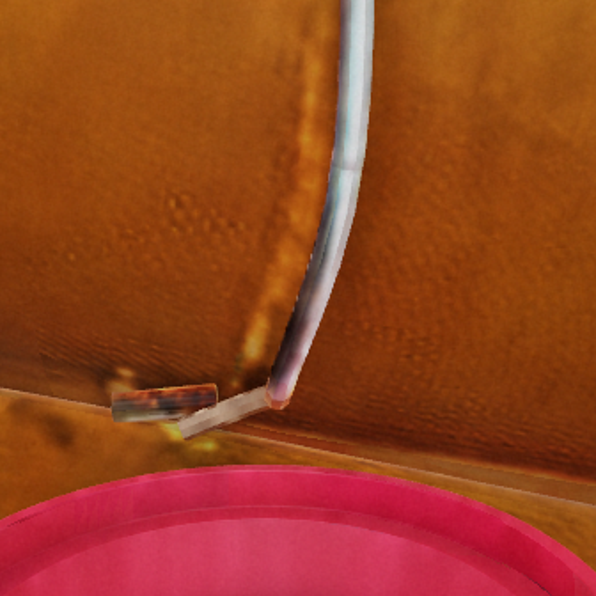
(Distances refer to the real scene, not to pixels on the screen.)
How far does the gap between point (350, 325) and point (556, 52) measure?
2.71 inches

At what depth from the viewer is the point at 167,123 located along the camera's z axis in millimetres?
158

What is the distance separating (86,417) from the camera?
19.1cm

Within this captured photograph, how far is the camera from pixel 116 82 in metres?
0.156

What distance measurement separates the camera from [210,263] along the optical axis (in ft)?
0.573

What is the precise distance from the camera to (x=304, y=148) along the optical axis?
0.511ft

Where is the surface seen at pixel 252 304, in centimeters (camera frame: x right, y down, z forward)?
(-1.0, 0.1, 17.9)

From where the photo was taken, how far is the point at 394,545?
145 millimetres

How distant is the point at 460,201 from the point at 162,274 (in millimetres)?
65

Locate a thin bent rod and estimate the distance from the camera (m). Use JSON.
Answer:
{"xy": [345, 204], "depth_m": 0.129}

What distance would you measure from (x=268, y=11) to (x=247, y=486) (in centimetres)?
8.6

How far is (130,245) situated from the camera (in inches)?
6.92

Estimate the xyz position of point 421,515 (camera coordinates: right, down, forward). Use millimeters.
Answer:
(21, 38, 146)

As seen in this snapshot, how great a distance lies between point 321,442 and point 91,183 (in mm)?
89

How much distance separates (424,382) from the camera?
18.8 centimetres
